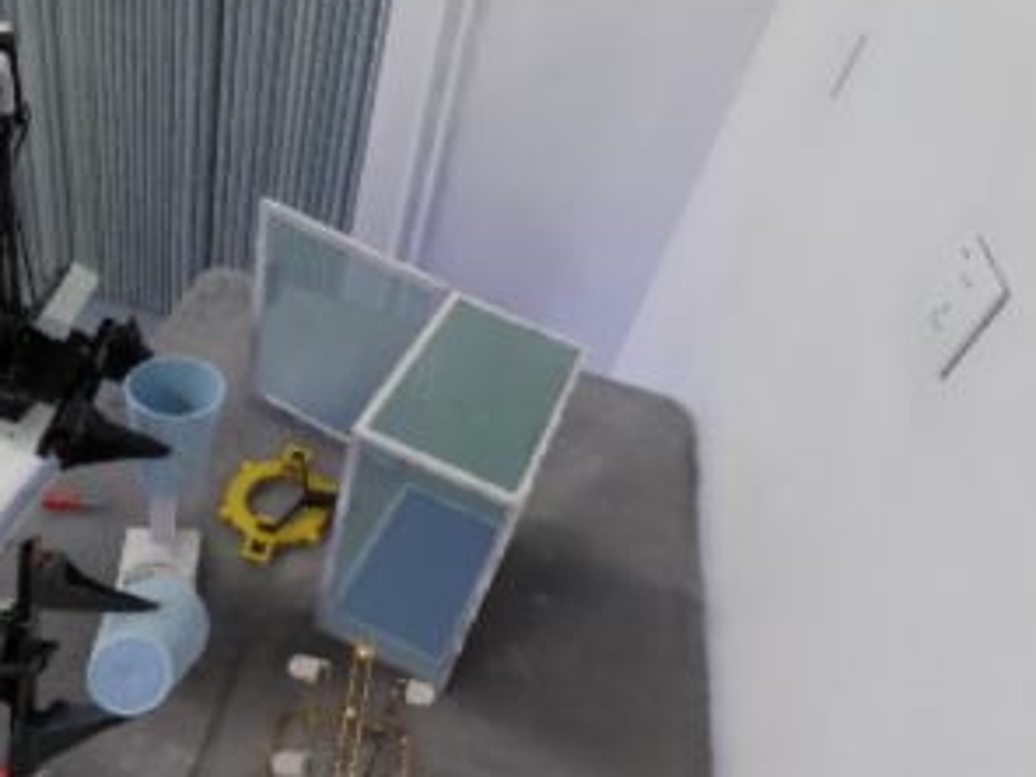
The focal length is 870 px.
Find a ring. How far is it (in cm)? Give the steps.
Location: (323, 505)
Edge pixels: (232, 521), (327, 483)
Apparent span = √((327 − 232)² + (521 − 483)²) = 102 px
Real span ≈ 11.9 cm
Distance = focal length × real span ÷ apparent span = 870 × 11.9 ÷ 102 = 101.5 cm
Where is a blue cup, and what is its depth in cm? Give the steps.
Location: (194, 390)
Edge pixels: (176, 357), (176, 493)
Apparent span = 493 − 357 = 136 px
Real span ≈ 12.1 cm
Distance = focal length × real span ÷ apparent span = 870 × 12.1 ÷ 136 = 77.4 cm
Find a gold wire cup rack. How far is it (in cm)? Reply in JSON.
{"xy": [281, 761], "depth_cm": 66.7}
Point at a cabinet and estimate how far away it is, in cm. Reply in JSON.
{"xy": [491, 390], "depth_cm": 78.6}
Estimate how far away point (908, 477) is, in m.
0.697
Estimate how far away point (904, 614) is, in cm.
64.9
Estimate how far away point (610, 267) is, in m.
1.961
